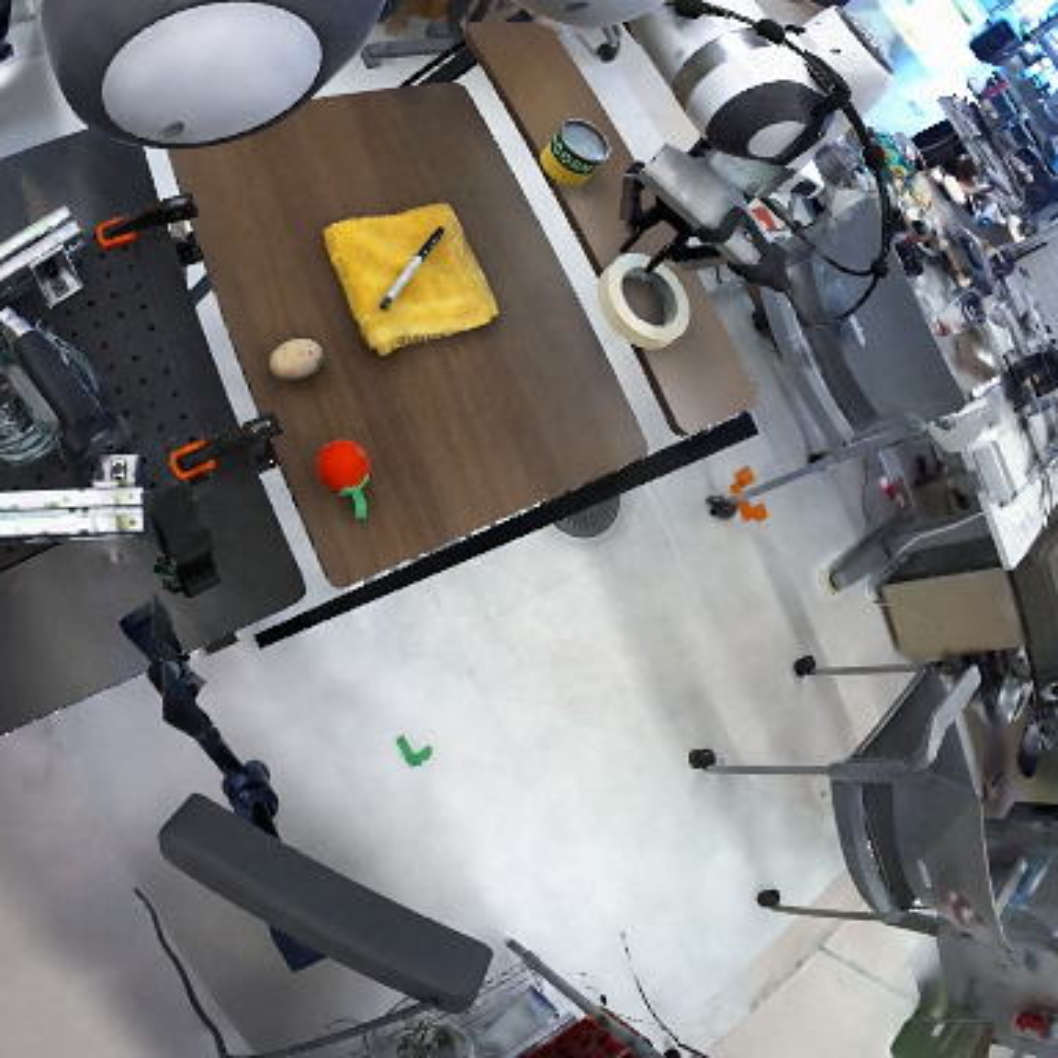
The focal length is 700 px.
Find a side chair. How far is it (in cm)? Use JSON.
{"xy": [935, 794], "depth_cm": 108.7}
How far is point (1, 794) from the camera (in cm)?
105.5
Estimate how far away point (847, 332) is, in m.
1.326
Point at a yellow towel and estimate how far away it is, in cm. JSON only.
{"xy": [439, 287], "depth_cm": 79.9}
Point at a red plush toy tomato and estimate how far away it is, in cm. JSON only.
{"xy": [340, 458], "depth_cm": 68.7}
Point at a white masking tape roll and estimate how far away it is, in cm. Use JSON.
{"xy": [629, 323], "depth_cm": 73.2}
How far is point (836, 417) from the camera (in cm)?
145.3
